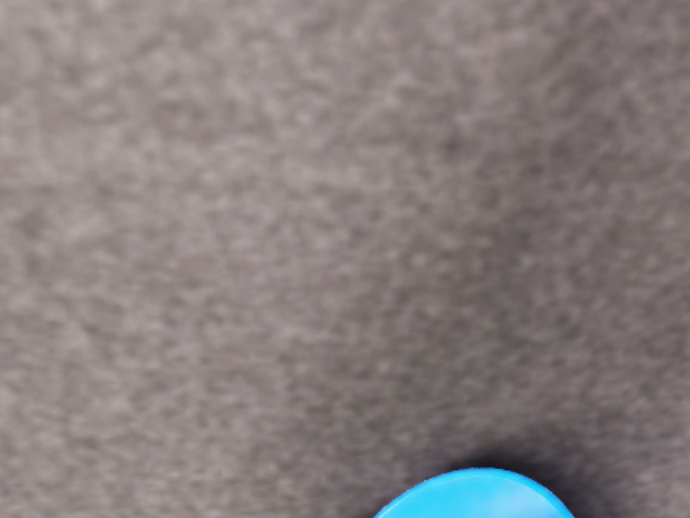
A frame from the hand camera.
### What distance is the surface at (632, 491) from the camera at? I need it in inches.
9.5 inches

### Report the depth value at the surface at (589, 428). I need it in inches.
9.0 inches

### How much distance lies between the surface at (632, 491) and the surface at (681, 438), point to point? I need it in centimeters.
1.7 centimeters

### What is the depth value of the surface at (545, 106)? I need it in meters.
0.183 meters

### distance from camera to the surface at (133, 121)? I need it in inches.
7.0 inches

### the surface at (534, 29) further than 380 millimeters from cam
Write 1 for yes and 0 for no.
0

